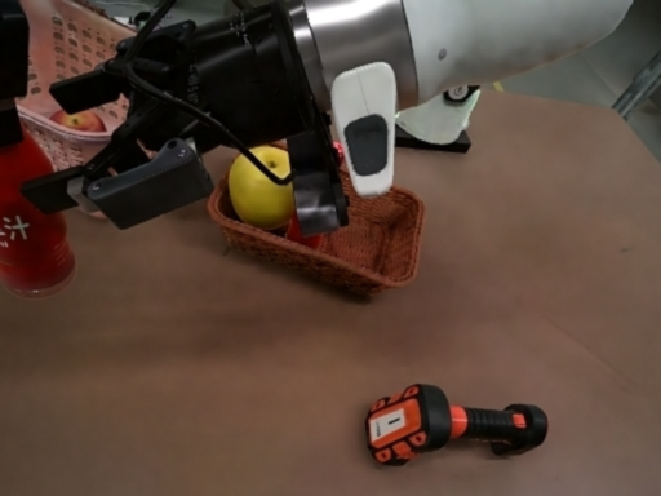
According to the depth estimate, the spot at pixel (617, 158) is 1124 mm from the camera.
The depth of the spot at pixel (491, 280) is 773 mm.
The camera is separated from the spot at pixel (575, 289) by 811 mm.
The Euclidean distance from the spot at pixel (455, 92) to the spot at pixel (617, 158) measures 540 mm.
